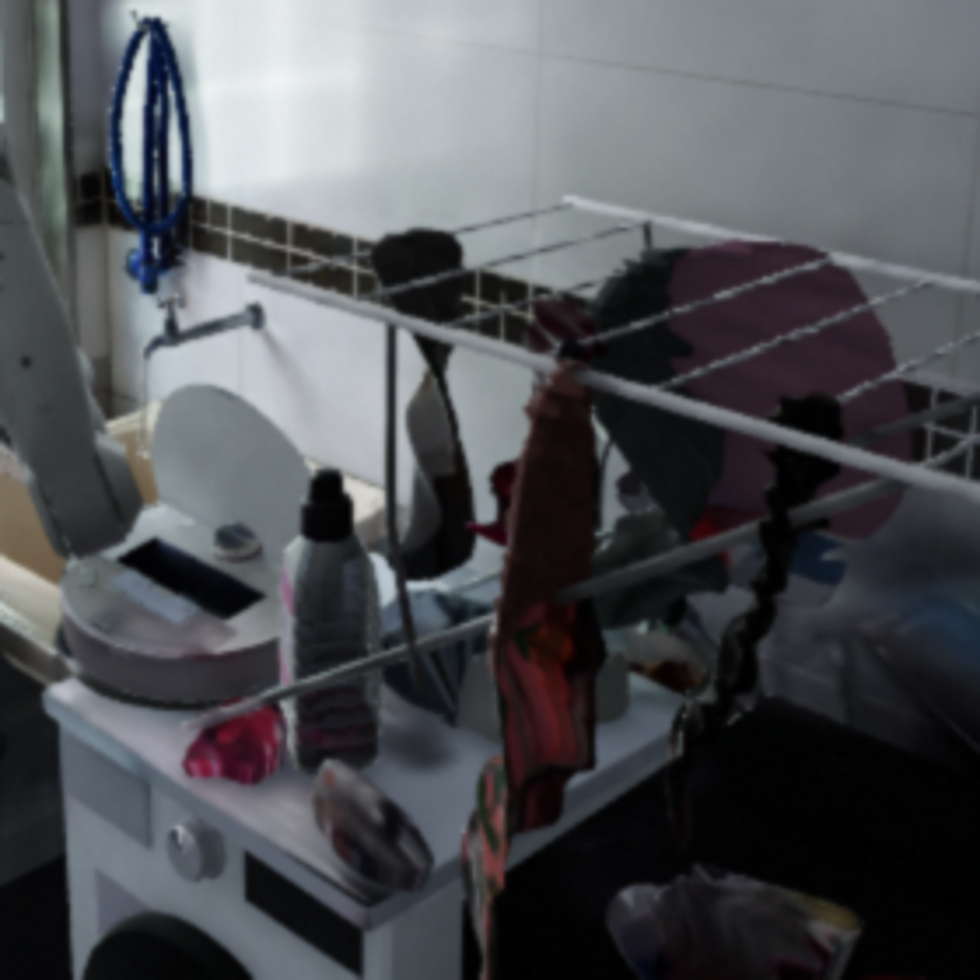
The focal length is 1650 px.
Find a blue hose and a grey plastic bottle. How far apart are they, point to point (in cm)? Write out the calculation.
Blue hose: at (159, 106), depth ≈ 259.6 cm
Grey plastic bottle: at (320, 568), depth ≈ 173.8 cm
Gap across the image ≈ 66.3 cm
Depth gap = 259.6 − 173.8 = 85.8 cm
Straight-line distance = √(gap across the image² + depth gap²) = √(66.3² + 85.8²) = 108.4 cm
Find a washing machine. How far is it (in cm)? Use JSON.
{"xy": [96, 771], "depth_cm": 191.1}
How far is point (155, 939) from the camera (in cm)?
184.9
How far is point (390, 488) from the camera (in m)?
1.543
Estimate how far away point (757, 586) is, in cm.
127.8
